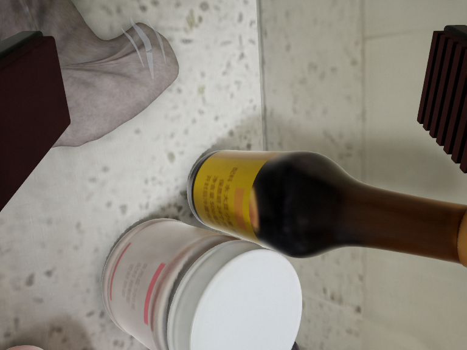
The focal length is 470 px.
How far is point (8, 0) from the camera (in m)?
0.266
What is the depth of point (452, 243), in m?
0.232
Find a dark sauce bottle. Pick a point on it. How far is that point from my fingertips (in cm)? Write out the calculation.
Where the fingertips would meet: pixel (242, 64), depth ≈ 12.0 cm
Dark sauce bottle: pixel (272, 214), depth ≈ 29.8 cm
Ahead = object depth − fingertip depth = 29.8 − 12.0 = 17.8 cm
Right of the fingertips ≈ 2.2 cm
Down from the fingertips ≈ 5.3 cm
Total distance = √(ahead² + right² + down²) = √(17.8² + 2.2² + 5.3²) = 18.7 cm
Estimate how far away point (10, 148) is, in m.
0.084
